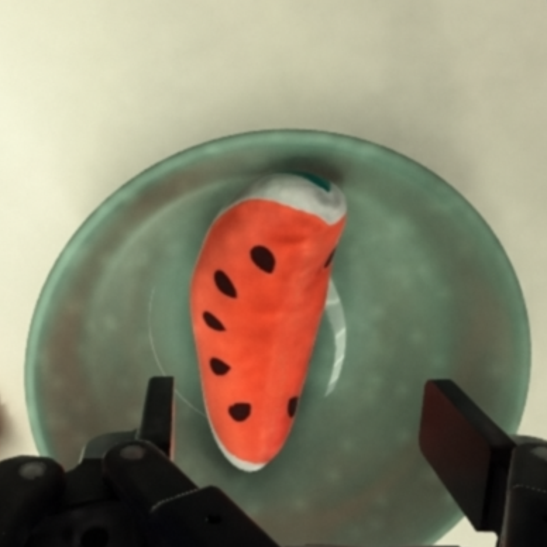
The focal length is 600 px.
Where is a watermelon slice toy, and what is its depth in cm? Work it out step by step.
Location: (254, 315)
Opposite edges: (190, 298), (317, 332)
Size in pixels = √((317 − 190)² + (332 − 298)²) = 131 px
Actual size ≈ 5.1 cm
Distance = focal length × actual size / size in pixels = 600 × 5.1 / 131 = 23.4 cm
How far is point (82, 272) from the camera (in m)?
0.197
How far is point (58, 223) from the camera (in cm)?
26.8
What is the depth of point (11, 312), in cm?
27.8
